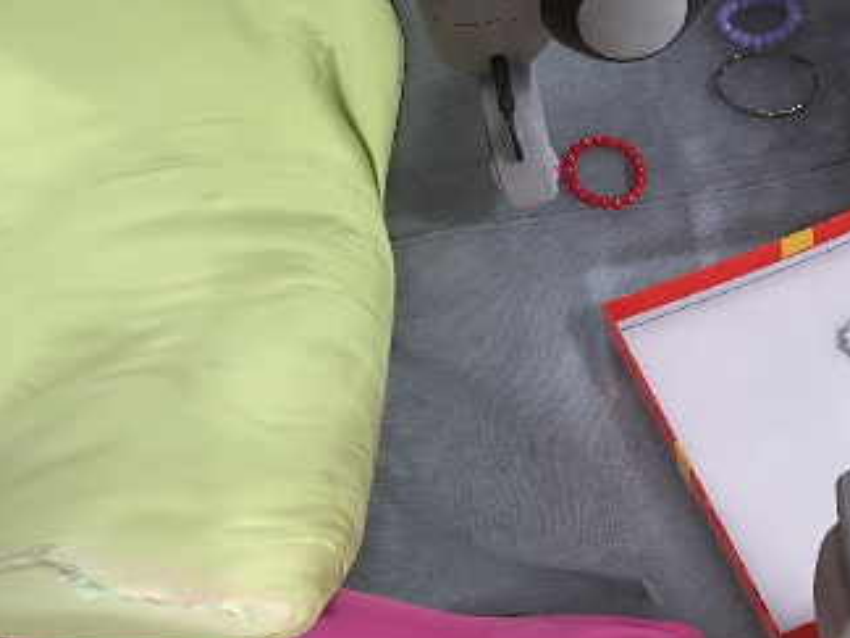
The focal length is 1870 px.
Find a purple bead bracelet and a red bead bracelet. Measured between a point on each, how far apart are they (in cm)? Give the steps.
Purple bead bracelet: at (777, 32), depth ≈ 134.9 cm
Red bead bracelet: at (630, 150), depth ≈ 130.8 cm
Offset in the image plane ≈ 14.1 cm
Depth offset = 134.9 - 130.8 = 4.1 cm
Straight-line distance = √(offset in the image plane² + depth offset²) = √(14.1² + 4.1²) = 14.7 cm
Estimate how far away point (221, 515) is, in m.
0.974
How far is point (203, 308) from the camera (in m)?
1.155
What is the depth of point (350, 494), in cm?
102.8
